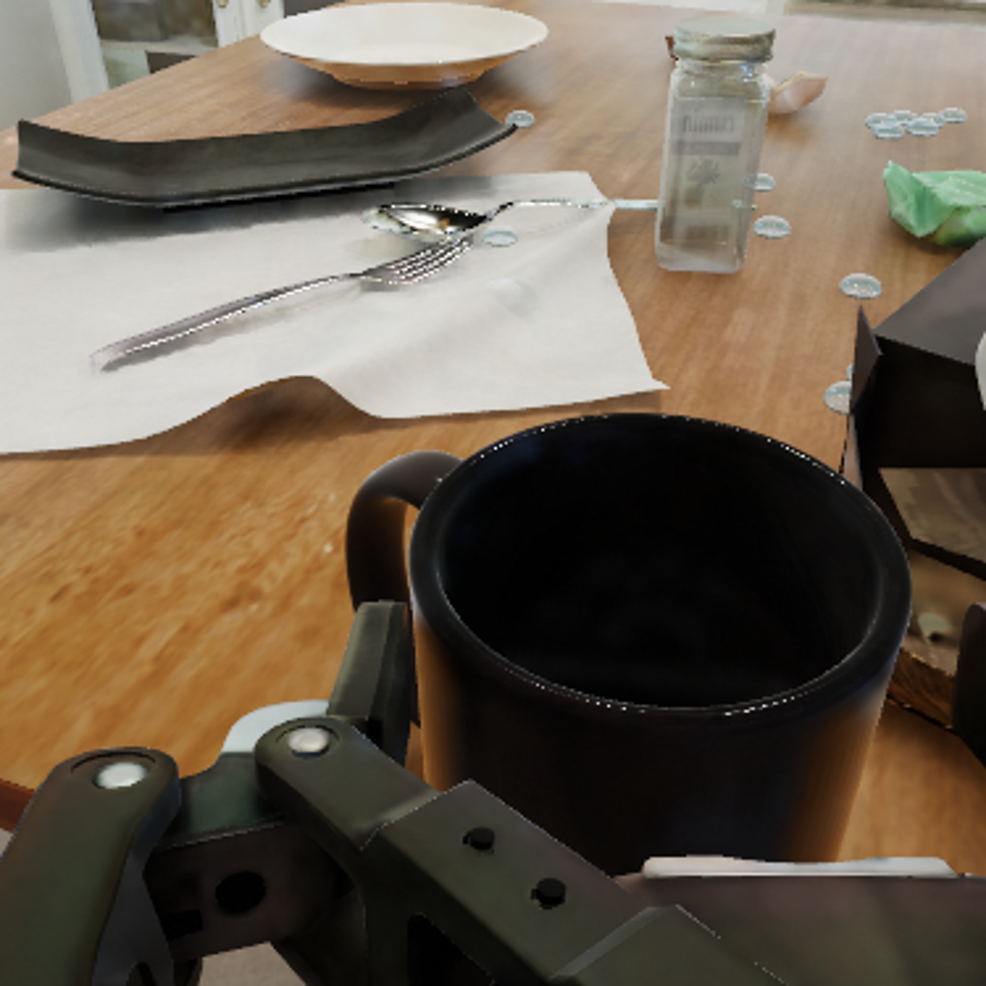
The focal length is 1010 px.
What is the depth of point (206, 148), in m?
0.588
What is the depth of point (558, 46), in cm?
87.3
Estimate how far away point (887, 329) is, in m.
0.294
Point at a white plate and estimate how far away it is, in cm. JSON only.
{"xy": [369, 43], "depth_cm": 83.6}
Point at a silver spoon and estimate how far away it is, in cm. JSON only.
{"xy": [398, 222], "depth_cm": 51.5}
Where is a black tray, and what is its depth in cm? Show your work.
Location: (211, 180)
Endpoints: (11, 172), (514, 133)
Apparent span = √((514 − 11)² + (172 − 133)²) = 505 px
Actual span ≈ 25.7 cm
Depth = focal length × actual span / apparent span = 1010 × 25.7 / 505 = 51.4 cm
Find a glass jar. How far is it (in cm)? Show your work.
Location: (708, 101)
Endpoints: (702, 270), (722, 65)
Apparent span = √((722 − 702)² + (270 − 65)²) = 206 px
Actual span ≈ 9.0 cm
Depth = focal length × actual span / apparent span = 1010 × 9.0 / 206 = 44.1 cm
